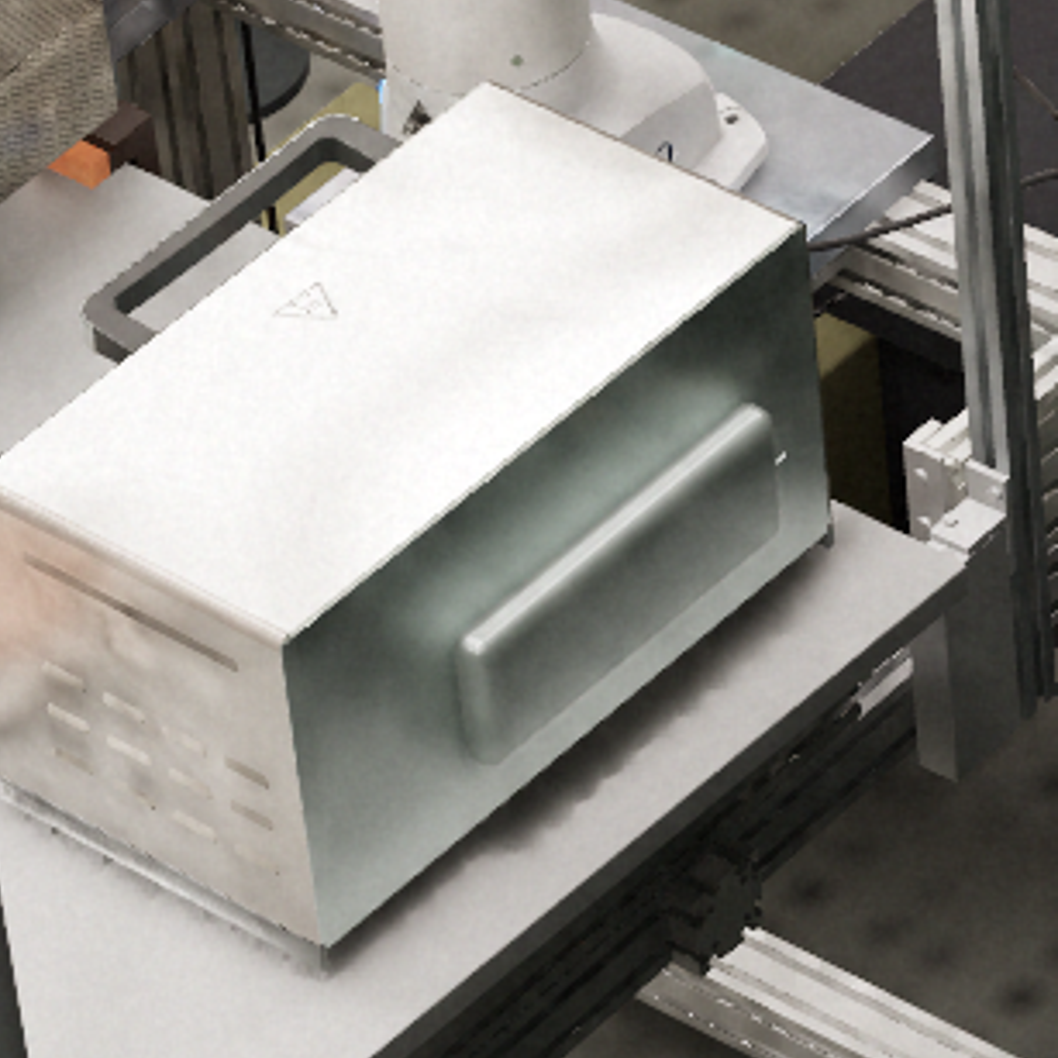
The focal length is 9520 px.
Hey, how wide's the silver toaster oven seen at column 360, row 618, in feet?
=> 1.0 feet
What size is the silver toaster oven seen at column 360, row 618 along its longest edge, in feet?
=> 1.5 feet
